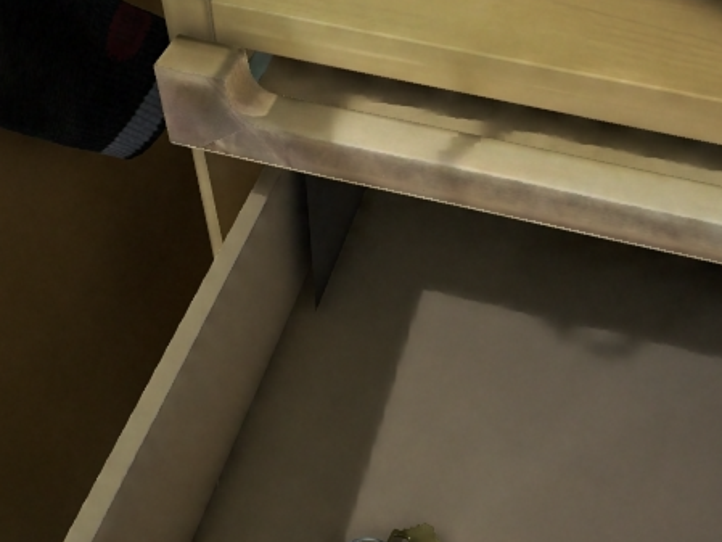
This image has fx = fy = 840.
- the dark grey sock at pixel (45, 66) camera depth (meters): 0.352
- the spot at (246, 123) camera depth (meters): 0.300
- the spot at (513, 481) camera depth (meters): 0.368
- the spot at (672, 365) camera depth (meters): 0.404
